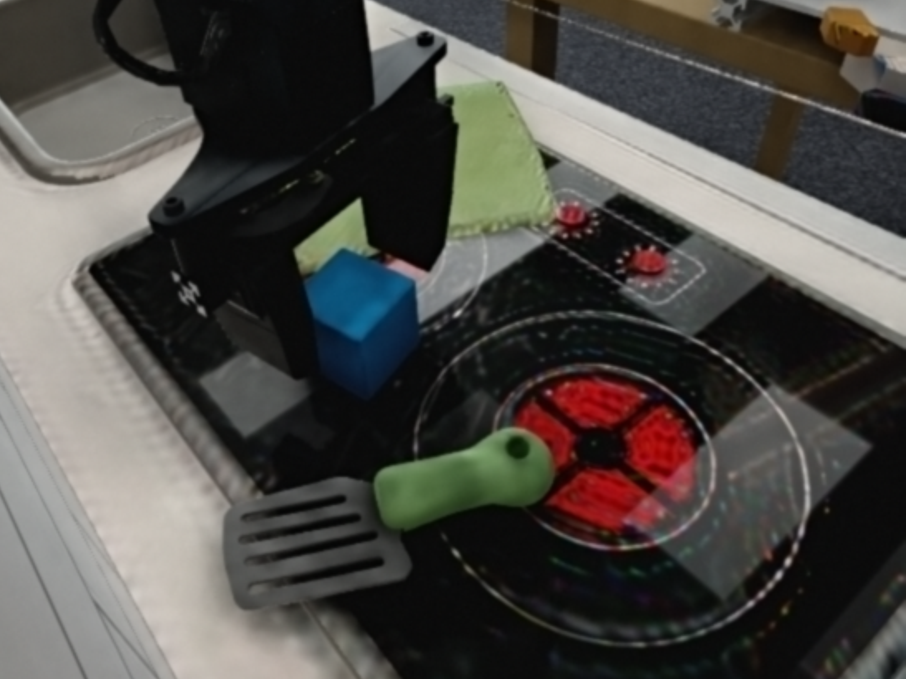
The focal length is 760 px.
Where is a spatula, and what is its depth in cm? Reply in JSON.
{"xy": [507, 469], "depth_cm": 19.8}
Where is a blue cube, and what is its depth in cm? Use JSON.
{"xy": [358, 297], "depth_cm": 23.0}
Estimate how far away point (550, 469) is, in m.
0.20
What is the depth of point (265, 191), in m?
0.18
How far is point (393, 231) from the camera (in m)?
0.24
